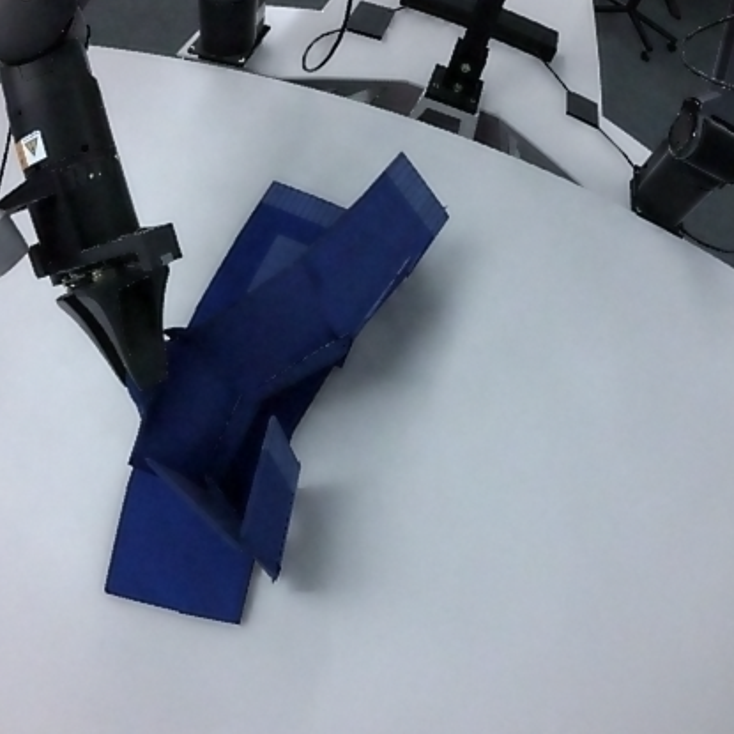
In camera coordinates, the trousers at (223,402) has a depth of 363 millimeters.
Point (727,467) appears at a camera distance of 496 millimeters.
The additional distance from the camera to point (347,91), beyond point (211,105), is 107 millimeters.
distance from the trousers at (223,402) to point (428,361) is roughly 194 millimeters
